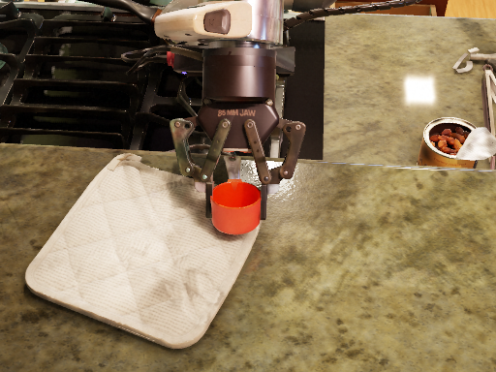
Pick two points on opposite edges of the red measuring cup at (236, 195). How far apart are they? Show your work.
Physical span ≈ 5.0 cm
Edge pixels: (213, 195), (260, 195)
Span in pixels = 260 - 213 = 47 px
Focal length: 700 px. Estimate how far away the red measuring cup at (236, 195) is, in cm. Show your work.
Distance from the camera = focal length * physical span / span in pixels = 700 * 5.0 / 47 = 74.5 cm
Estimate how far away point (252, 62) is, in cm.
68.2
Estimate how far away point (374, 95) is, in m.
1.17
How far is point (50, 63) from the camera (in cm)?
123.5
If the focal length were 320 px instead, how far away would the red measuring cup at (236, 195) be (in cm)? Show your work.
Distance from the camera = focal length * physical span / span in pixels = 320 * 5.0 / 47 = 34.0 cm
